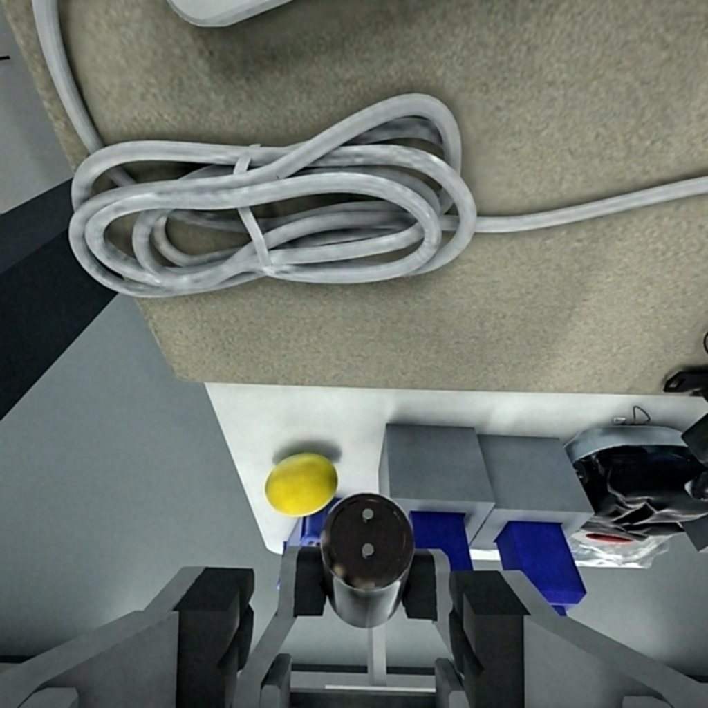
In this picture, how far from the camera is the grey box located at (444, 478)? No need to be exact. Tell me briefly. I'd estimate 0.33 meters.
Give me the depth of the capacitor located at (375, 589). No need to be exact. Tell me briefly. 0.10 meters, roughly.
Is it more than 0.17 meters from the camera to the yellow lemon located at (297, 489)? Yes.
Tell me how far into the scene pixel (54, 387) sits, measured from the camera. No need to be exact. Tell me briefly. Roughly 1.48 meters from the viewpoint.
